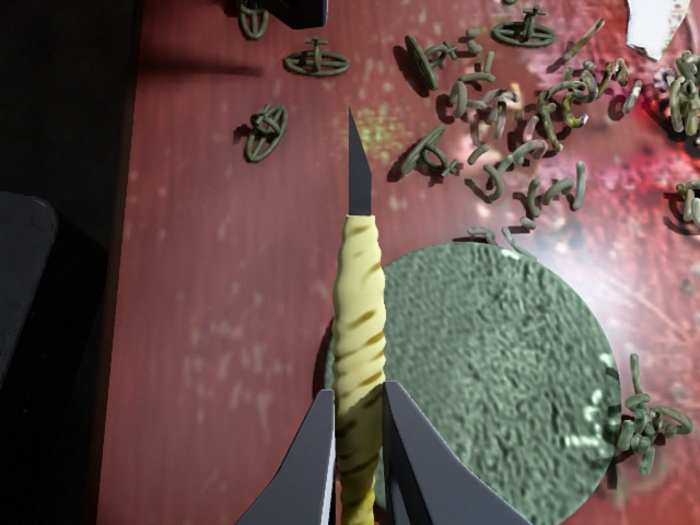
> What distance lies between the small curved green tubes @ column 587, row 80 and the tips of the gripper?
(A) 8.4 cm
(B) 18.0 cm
(B) 18.0 cm
